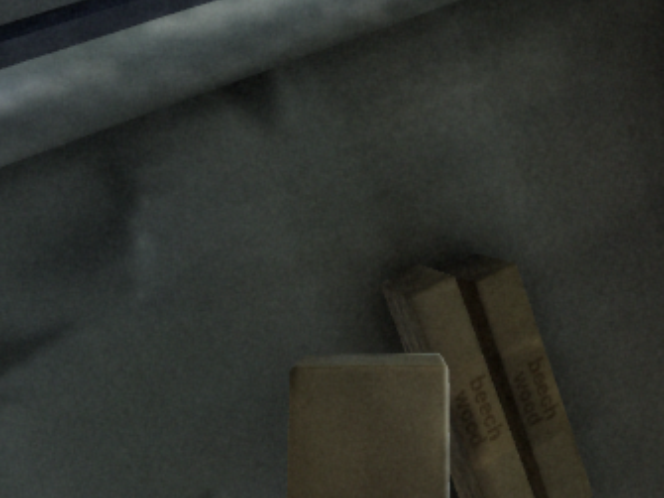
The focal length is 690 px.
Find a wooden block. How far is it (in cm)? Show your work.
Pixel: (337, 489)
Edges: (287, 494), (449, 494)
Size in the image = 449 - 287 = 162 px
Actual size ≈ 2.5 cm
Distance = focal length × actual size / size in the image = 690 × 2.5 / 162 = 10.6 cm
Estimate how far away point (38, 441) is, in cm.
17.8
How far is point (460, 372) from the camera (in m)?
0.19
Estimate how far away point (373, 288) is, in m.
0.21
